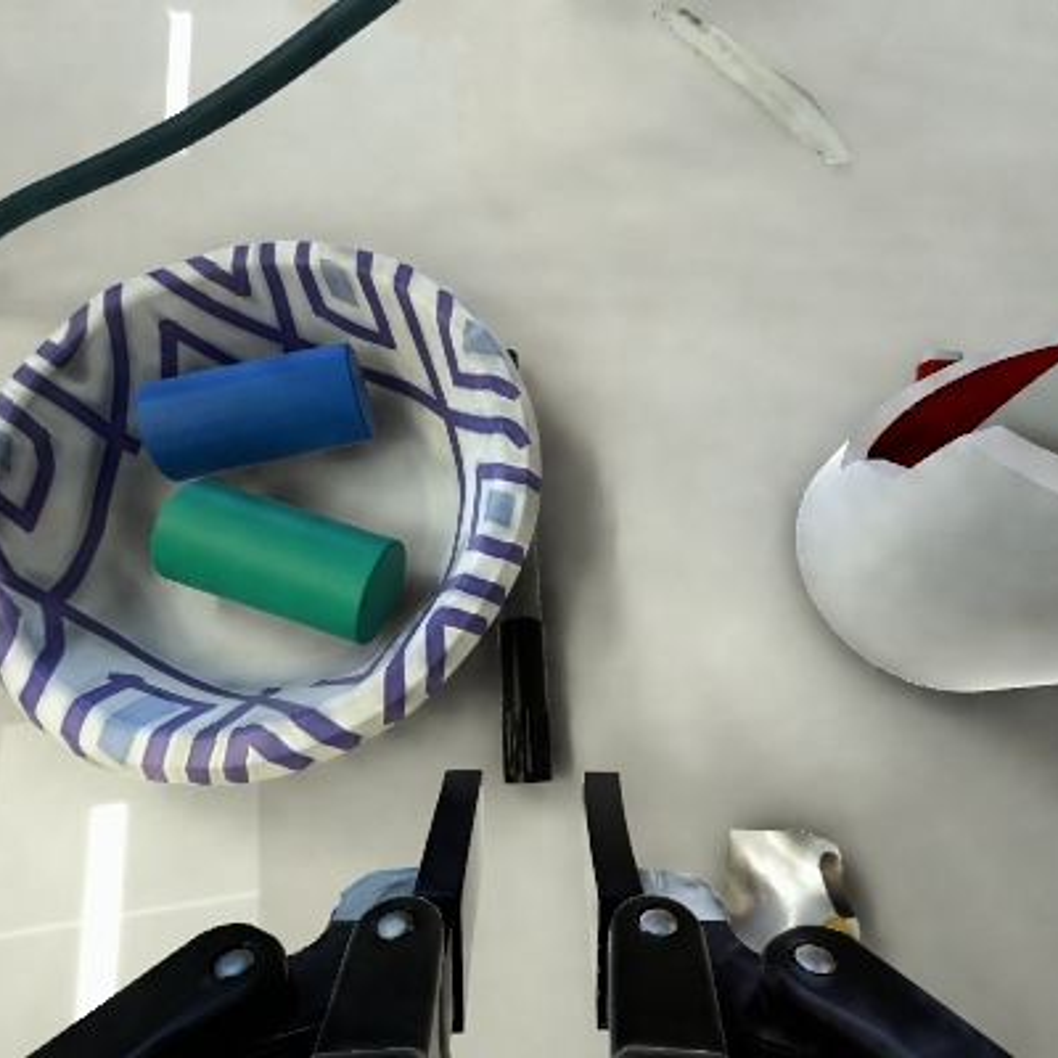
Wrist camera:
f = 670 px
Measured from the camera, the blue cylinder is 18 cm away.
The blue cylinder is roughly 3 cm across.
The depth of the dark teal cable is 20 cm.
